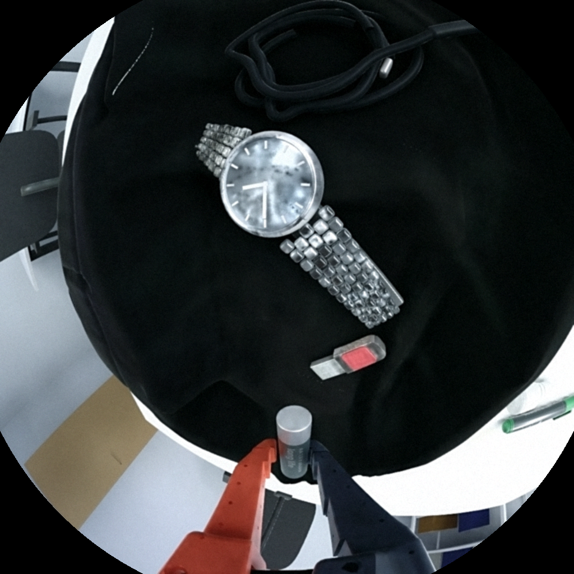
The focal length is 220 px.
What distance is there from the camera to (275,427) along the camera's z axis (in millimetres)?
138

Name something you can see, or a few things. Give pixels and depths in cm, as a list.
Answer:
- silver wristwatch [264, 176]: 7.0 cm
- black coiled cord [263, 79]: 5.9 cm
- grey battery [298, 444]: 7.2 cm
- usb stick [365, 356]: 9.9 cm

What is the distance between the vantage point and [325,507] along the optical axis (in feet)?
0.168

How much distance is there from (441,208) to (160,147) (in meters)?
0.113

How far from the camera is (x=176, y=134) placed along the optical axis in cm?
7.4

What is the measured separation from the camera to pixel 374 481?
21.6 cm

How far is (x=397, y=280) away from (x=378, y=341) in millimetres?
30

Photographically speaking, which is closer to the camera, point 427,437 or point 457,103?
point 457,103

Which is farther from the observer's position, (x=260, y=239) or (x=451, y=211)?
(x=260, y=239)

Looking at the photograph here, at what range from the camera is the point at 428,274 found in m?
0.079

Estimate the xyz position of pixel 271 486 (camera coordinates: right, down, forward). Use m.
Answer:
(-0.035, 0.447, 0.353)

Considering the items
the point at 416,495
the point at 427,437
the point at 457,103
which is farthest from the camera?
the point at 416,495

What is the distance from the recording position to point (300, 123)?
0.070 m

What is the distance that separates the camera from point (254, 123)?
0.076 metres

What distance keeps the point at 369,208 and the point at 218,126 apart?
7.1 centimetres

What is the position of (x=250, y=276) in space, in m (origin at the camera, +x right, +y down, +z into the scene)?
(-0.018, -0.005, 0.110)

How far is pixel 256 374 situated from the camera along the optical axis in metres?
0.142

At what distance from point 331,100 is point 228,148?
4.3cm
